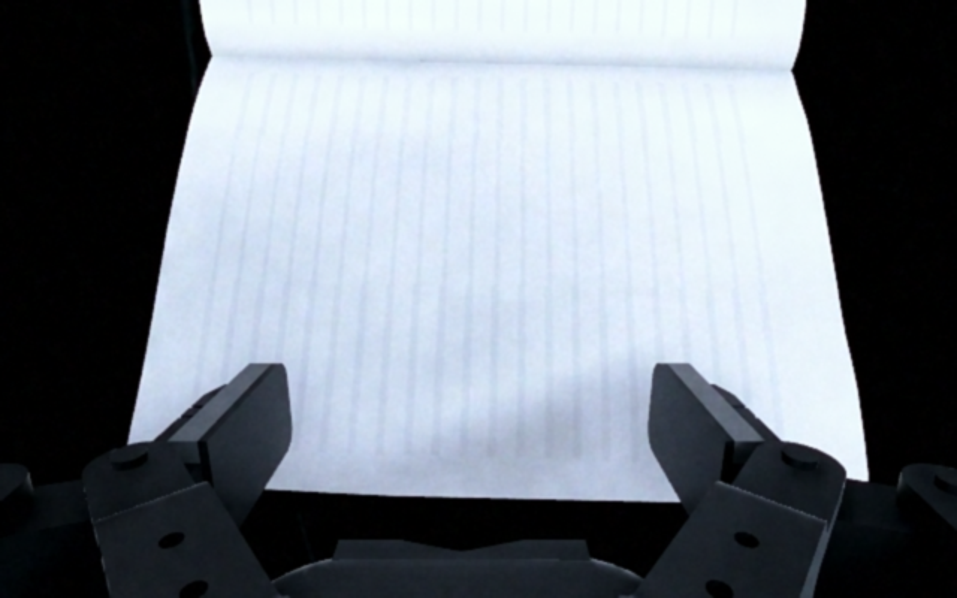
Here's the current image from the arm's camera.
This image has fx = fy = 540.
Q: how much left or right till im lined up with the point at (719, 183)
Answer in cm. Round it.
A: Right 8 centimetres
Q: Side offset from my fingertips to the point at (41, 120), in cm? Round it.
A: Left 16 centimetres
Q: How deep is the point at (41, 120) relative to the fingertips, in the gripper's pointing direction, in cm? Round it.
A: 8 centimetres
